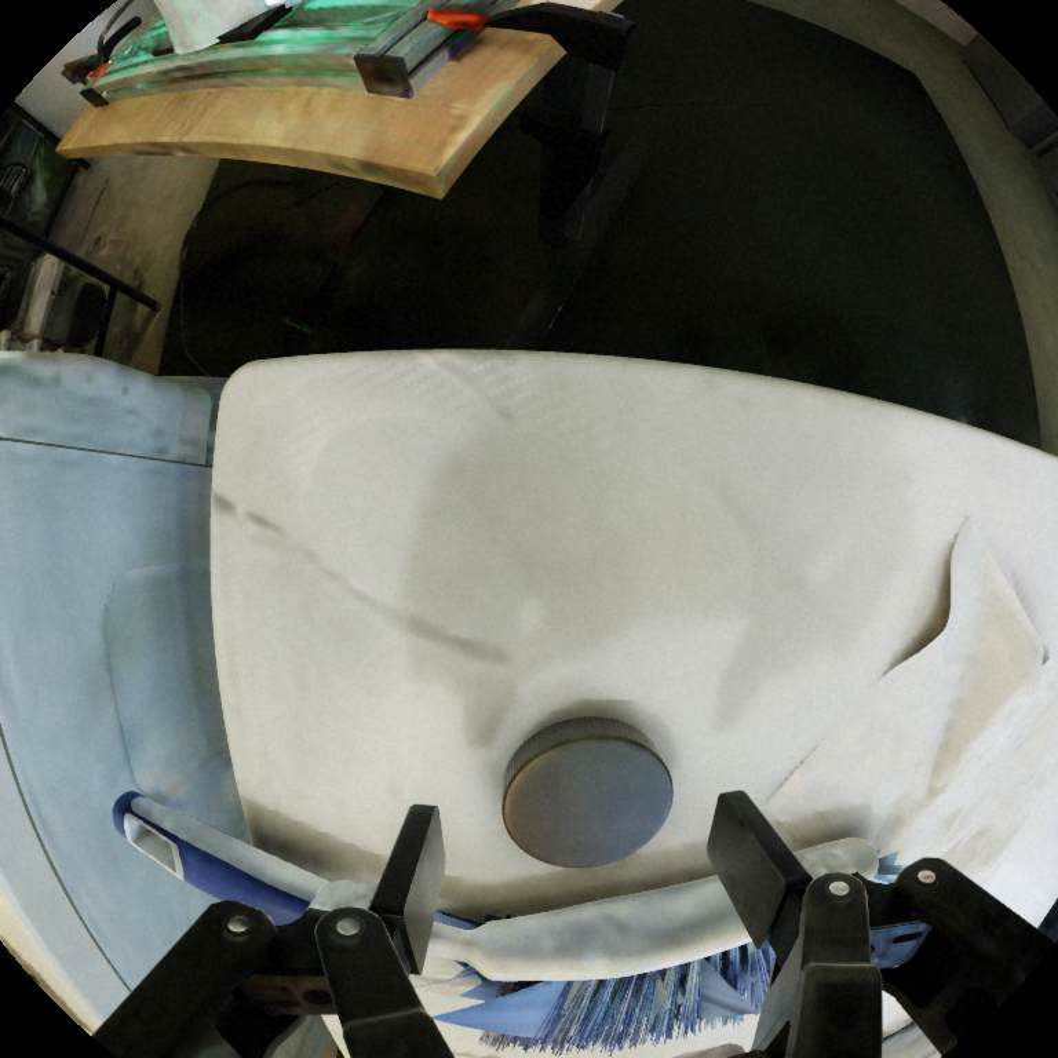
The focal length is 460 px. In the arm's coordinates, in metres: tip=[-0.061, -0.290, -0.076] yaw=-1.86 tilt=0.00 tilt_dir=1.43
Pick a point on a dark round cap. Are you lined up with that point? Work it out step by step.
Dark round cap: at (599, 807)
Spot straight below the gripper: (575, 791)
Gap right in the image ≈ 0.007 m
Gap up in the image ≈ -0.006 m
Image right, in the arm's axes = (cos(yaw), sin(yaw)) = (cos(-1.86), sin(-1.86)) = (-0.285, -0.958)
Image up, in the arm's axes = (-sin(yaw), cos(yaw)) = (0.958, -0.285)
Move = gap right * image right + gap up * image up = 0.007 * (-0.285, -0.958) + (-0.006) * (0.958, -0.285) = (-0.008, -0.005) m
Target = tip + move = (-0.061, -0.290) + (-0.008, -0.005) = (-0.069, -0.295) m
Length of the move = sqrt((-0.008)^2 + (-0.005)^2) = 0.009 m
Lined up (within 0.02 m)? 0.009 < 0.02, so yes
